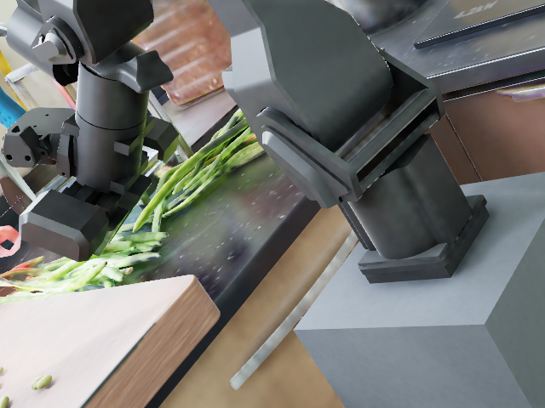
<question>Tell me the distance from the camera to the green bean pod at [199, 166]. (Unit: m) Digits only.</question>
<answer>0.908</answer>
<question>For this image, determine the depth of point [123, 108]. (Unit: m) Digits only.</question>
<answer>0.722</answer>
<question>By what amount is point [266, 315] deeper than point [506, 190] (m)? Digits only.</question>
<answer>0.152</answer>
